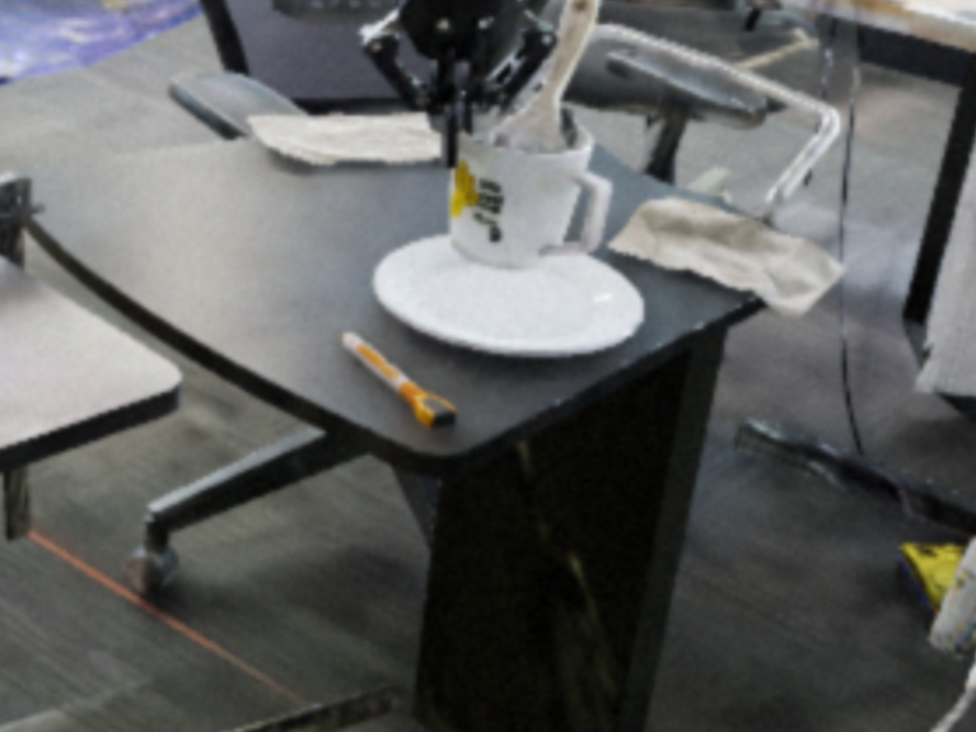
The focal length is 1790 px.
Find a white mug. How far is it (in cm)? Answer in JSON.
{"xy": [491, 211], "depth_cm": 118.2}
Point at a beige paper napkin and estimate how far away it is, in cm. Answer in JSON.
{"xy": [704, 246], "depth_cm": 137.6}
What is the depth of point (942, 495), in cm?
241.2
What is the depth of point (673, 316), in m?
1.27
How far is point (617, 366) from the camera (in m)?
1.20
